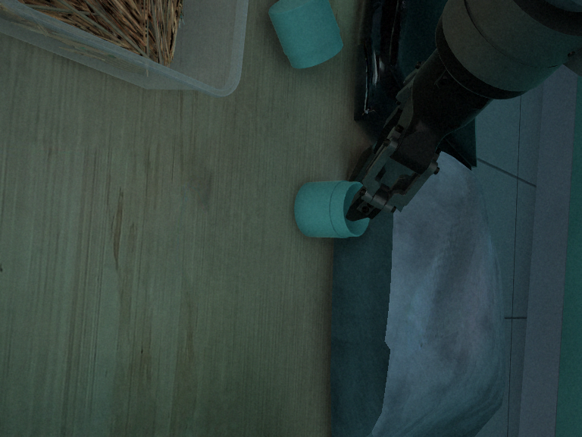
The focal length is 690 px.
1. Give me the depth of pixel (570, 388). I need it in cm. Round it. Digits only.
196
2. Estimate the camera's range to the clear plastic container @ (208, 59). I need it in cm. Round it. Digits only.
47
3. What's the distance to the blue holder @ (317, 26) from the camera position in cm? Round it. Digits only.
57
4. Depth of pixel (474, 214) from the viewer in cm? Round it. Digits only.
64
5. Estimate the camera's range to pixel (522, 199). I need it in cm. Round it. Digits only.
203
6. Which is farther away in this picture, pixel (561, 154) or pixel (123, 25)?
pixel (561, 154)
